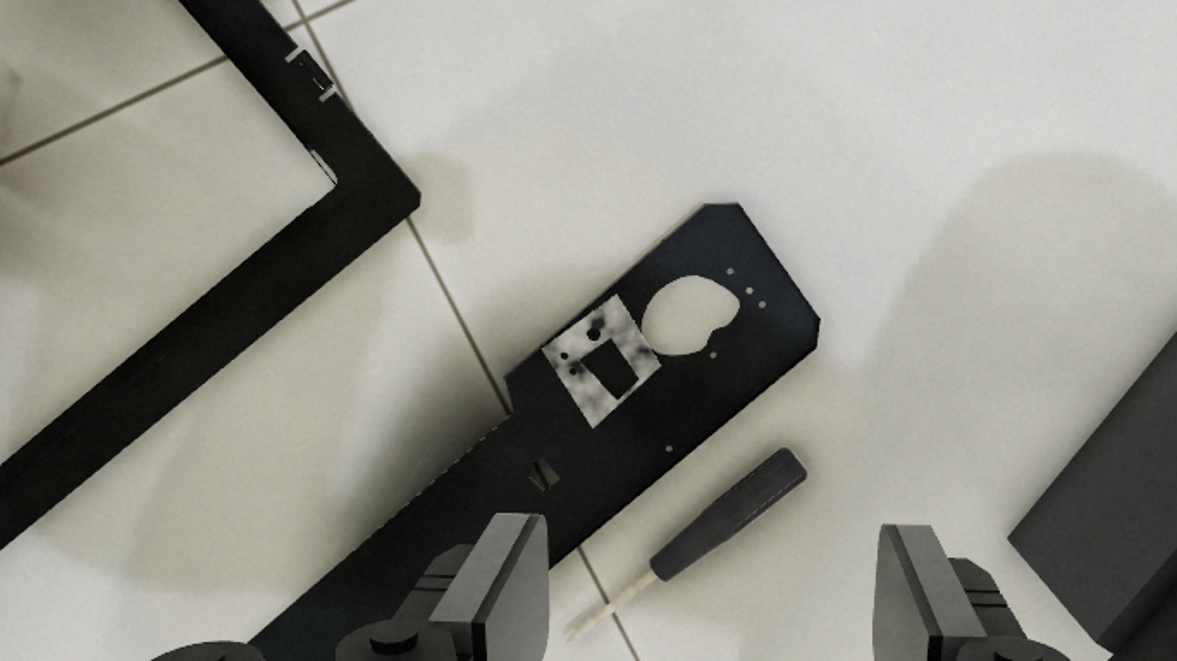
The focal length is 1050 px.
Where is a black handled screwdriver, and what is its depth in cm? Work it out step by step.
Location: (692, 549)
Opposite edges: (567, 642), (800, 458)
Size in the image = √((800 − 567)² + (642 − 458)²) = 297 px
Real size ≈ 13.6 cm
Depth = focal length × real size ÷ size in the image = 1050 × 13.6 ÷ 297 = 48.1 cm
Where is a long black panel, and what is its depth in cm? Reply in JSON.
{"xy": [601, 398], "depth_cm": 45.0}
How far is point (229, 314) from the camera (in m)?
0.428
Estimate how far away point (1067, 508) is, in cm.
46.1
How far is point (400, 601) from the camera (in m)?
0.476
